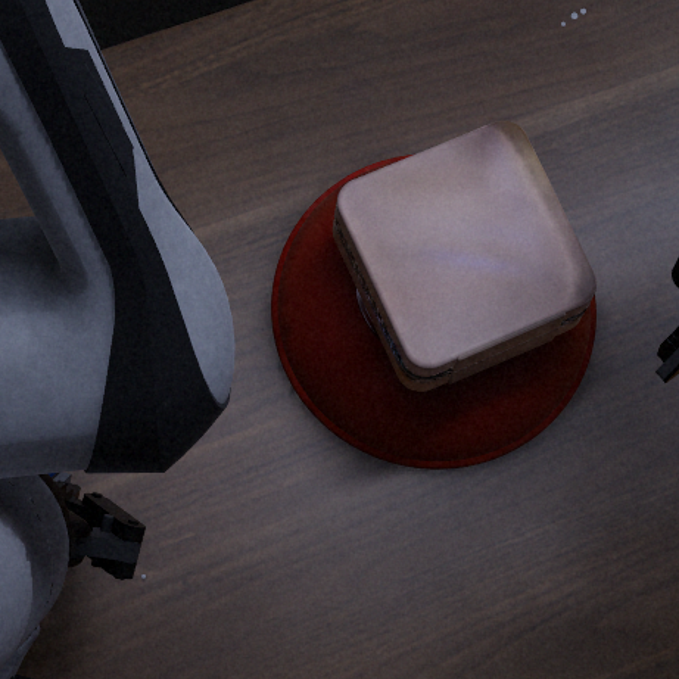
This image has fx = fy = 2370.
> Q: distance between the surface at <578, 501> and the pale pink box near <485, 268>?
150 mm.
> Where along the depth axis is the pale pink box near <485, 268>, counting from the camera?
1100 mm.
> Measure the straight-line distance from the surface at <271, 8> to the surface at <217, 251>.
136 mm.
> Estimate the real-world distance between the surface at <598, 124> and the surface at <488, 324>.
186 mm.
> Please report the distance between the lens and the surface at <488, 324>.
1096 mm.
> The surface at <271, 8> — depth?
1242 mm.
